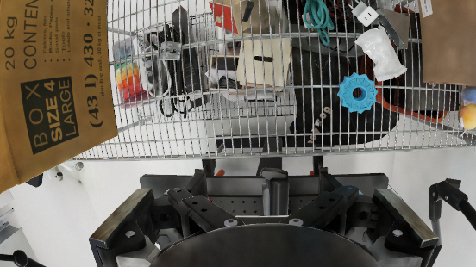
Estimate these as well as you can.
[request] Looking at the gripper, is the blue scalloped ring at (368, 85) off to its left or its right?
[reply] Right.
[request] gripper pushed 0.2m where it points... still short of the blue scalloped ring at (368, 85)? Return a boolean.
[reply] True
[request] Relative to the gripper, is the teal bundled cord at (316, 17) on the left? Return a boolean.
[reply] False
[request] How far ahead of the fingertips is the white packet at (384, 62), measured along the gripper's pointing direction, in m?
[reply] 0.257m.
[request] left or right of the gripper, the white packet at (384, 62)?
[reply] Right.
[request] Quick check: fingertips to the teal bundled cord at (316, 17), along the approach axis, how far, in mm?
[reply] 260mm.
